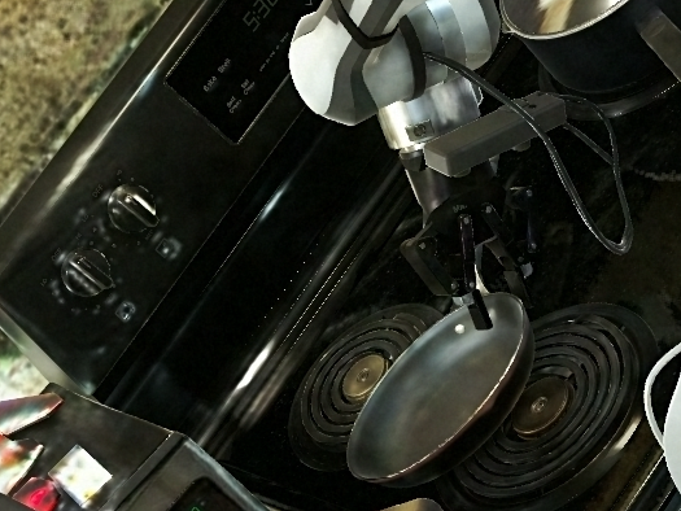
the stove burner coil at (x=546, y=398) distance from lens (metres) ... 2.75
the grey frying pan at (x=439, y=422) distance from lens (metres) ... 2.80
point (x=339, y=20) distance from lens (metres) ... 2.55
